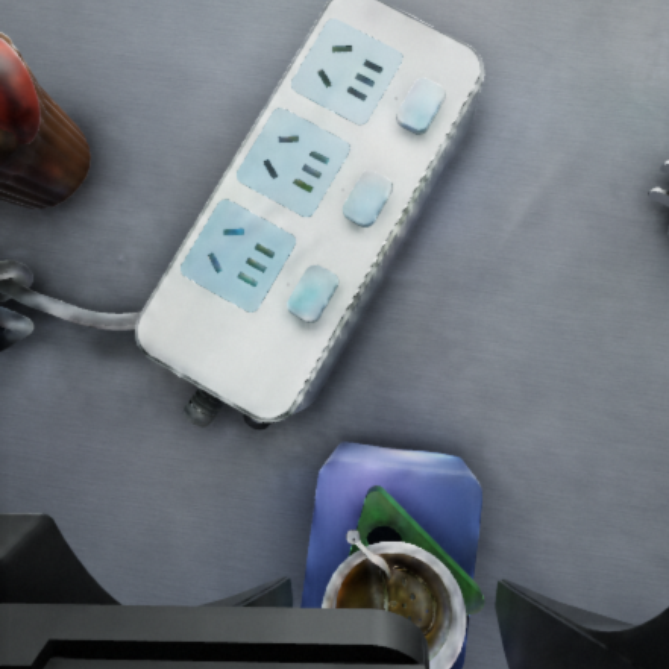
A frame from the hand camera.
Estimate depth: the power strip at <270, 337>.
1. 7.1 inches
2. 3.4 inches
1
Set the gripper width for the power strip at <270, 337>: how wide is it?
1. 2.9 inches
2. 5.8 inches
1
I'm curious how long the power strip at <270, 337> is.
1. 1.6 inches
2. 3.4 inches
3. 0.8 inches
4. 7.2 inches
4
